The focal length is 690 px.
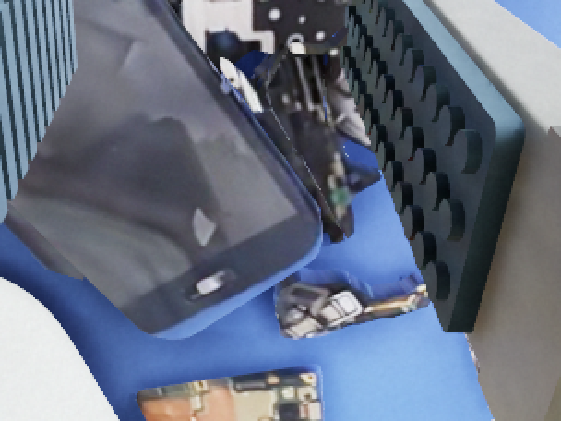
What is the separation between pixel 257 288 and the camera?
20.0 cm

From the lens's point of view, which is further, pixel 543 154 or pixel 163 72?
pixel 163 72

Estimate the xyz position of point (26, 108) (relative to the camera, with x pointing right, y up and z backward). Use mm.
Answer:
(-28, 11, -72)

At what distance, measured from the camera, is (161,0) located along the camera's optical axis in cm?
15.4

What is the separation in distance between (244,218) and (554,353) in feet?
0.473

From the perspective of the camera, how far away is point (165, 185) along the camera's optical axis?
0.179 m

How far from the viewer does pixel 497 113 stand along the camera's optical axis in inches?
1.96

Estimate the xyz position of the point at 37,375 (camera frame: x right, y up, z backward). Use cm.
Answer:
(-6.5, -4.4, -18.3)

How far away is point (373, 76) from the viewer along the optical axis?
0.079 m

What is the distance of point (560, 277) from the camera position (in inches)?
1.75

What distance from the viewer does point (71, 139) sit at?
0.557ft

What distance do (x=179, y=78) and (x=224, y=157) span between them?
24mm

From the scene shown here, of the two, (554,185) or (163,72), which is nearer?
(554,185)

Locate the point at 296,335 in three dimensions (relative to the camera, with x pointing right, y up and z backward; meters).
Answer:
(0.004, -0.037, -0.215)

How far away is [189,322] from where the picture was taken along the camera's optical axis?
20.5 cm

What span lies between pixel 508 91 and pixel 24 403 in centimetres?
15.5

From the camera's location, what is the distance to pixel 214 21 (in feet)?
0.525

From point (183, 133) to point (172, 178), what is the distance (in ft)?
0.044
